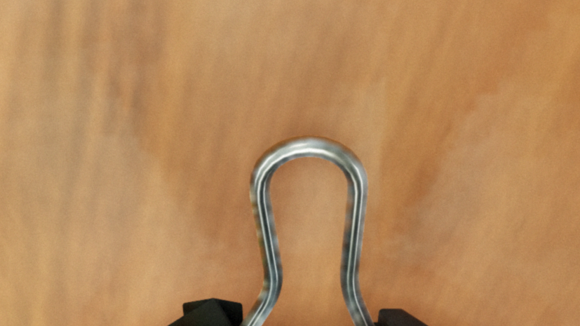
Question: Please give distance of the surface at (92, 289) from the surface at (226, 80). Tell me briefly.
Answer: Approximately 0.048 m.

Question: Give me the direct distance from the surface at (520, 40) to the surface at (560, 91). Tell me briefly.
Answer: 0.011 m

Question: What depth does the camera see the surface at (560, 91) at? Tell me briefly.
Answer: It's 0.114 m away.

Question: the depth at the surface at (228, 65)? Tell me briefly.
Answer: I'd say 0.112 m.

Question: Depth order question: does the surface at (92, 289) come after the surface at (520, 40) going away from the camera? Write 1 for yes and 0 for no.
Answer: 1

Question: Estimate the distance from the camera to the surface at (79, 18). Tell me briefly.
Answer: Roughly 0.107 m from the viewpoint.

